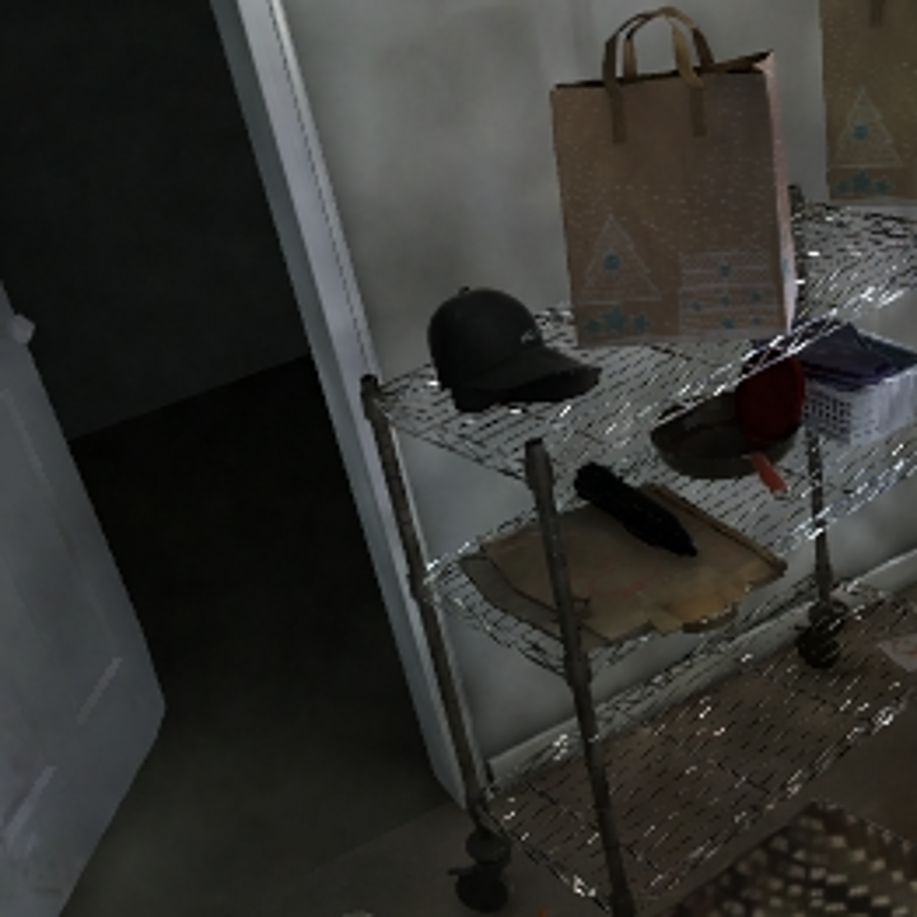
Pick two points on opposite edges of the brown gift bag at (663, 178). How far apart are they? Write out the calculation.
Actual span: about 32.0 cm
Edges: (560, 188), (786, 167)
Apparent span = sqrt((786 - 560)^2 + (188 - 167)^2) = 227 px
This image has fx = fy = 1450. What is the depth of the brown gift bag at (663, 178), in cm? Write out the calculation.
Distance = focal length * actual span / apparent span = 1450 * 32.0 / 227 = 204.4 cm
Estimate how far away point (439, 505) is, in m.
2.539
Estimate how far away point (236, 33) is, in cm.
208.4
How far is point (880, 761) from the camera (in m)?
2.766
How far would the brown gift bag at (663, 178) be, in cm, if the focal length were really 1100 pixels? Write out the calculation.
Distance = focal length * actual span / apparent span = 1100 * 32.0 / 227 = 155.1 cm
